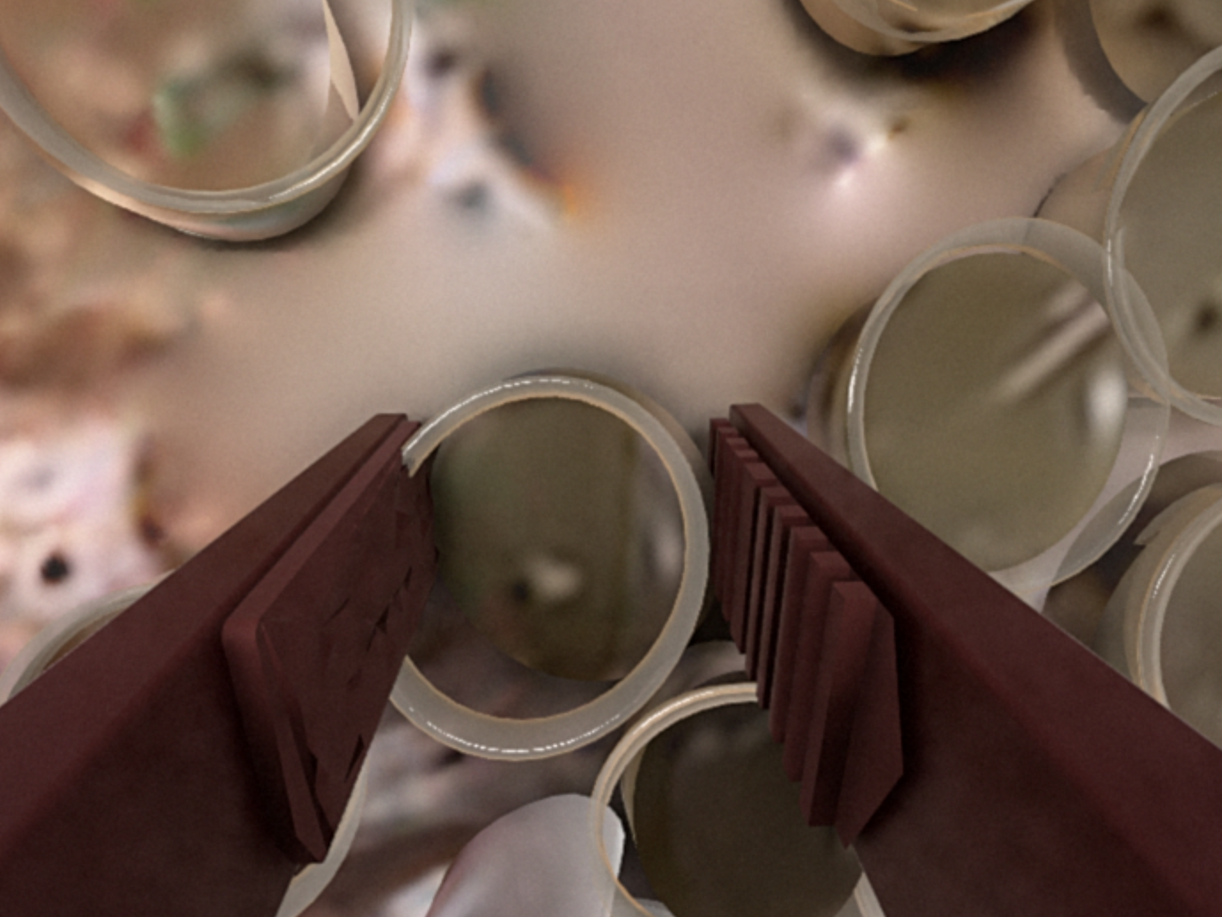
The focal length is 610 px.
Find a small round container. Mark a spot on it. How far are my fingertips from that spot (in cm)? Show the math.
Where the fingertips would meet: pixel (571, 492), depth ≈ 7.9 cm
Small round container: pixel (564, 543), depth ≈ 7.8 cm
Forward = object depth - fingertip depth = 7.8 - 7.9 = -0.1 cm
Right of the fingertips ≈ -0.1 cm
Down from the fingertips ≈ 0.7 cm
Distance = √(forward² + right² + down²) = √((-0.1)² + (-0.1)² + 0.7²) = 0.7 cm
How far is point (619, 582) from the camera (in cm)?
7.9
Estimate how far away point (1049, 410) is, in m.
0.077
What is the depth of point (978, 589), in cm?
3.6
